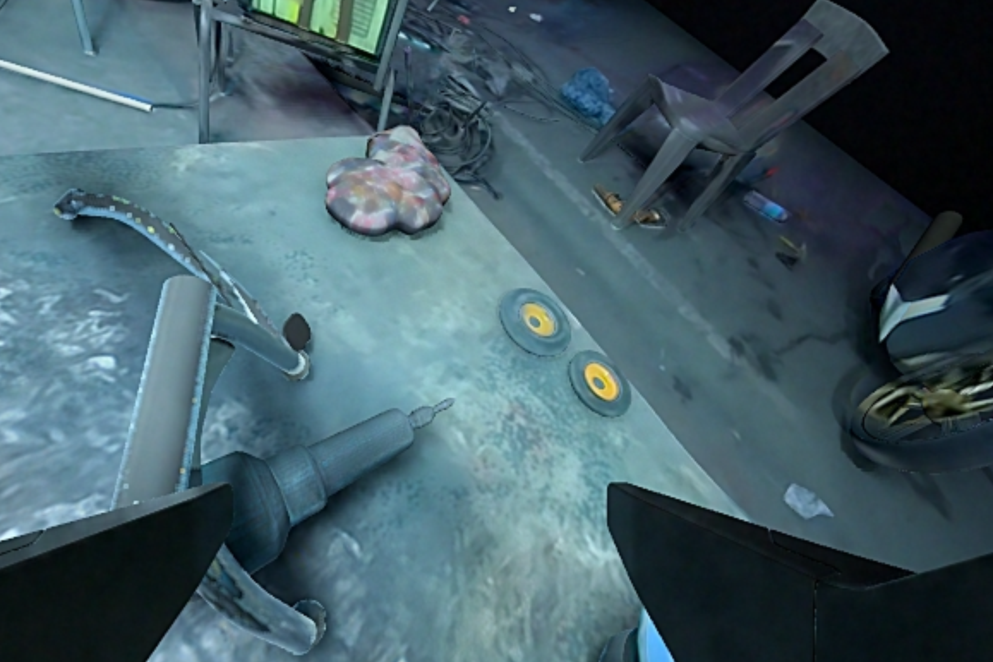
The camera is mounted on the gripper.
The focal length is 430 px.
The displacement from the fingertips to the surface at (x=335, y=546) in the end-effector frame is 74 mm to the left, 128 mm down and 207 mm forward.
Of the two candidates, the yellow centred grinding disc located at (x=551, y=331) and the surface at (x=47, y=479), the one nearest the TCP is the surface at (x=47, y=479).
The photo places the mottled pink cloth located at (x=383, y=189) at a depth of 488 mm.
In this image, the mottled pink cloth located at (x=383, y=189) sits on the gripper's left.
In the gripper's camera frame, the direction toward the mottled pink cloth located at (x=383, y=189) is up.
